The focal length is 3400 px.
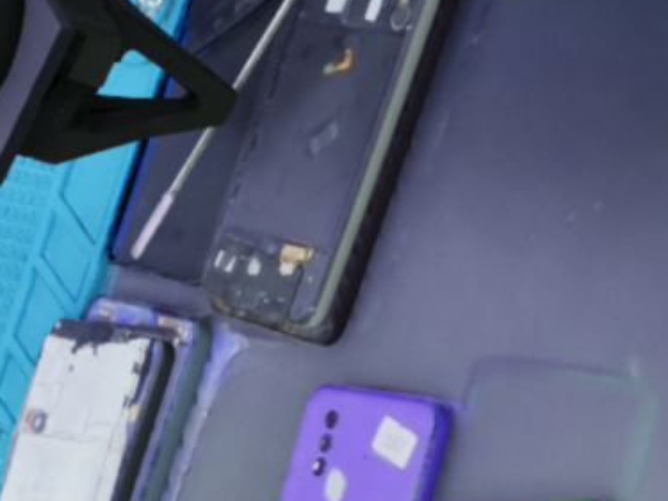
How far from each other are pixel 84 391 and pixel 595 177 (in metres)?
0.261

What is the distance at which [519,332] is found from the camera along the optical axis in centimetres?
119.9

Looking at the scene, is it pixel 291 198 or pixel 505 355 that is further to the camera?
pixel 291 198

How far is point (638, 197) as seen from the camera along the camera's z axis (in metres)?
1.174

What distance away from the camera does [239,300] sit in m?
1.297

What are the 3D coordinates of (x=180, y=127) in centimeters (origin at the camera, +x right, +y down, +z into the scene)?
(-5.7, -4.6, 127.8)

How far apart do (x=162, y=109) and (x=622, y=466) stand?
243mm

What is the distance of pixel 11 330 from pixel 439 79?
0.829ft

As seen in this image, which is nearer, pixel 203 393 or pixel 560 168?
pixel 560 168

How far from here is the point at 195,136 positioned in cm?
137.7

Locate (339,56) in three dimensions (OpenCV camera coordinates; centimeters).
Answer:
(0.2, -7.4, 129.6)

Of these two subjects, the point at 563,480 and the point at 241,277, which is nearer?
the point at 563,480

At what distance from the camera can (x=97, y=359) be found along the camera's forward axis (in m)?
1.352

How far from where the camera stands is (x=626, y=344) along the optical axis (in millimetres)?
1157

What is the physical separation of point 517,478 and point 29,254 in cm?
33.0

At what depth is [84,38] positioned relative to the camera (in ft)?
3.936

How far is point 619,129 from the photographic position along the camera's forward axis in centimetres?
119.2
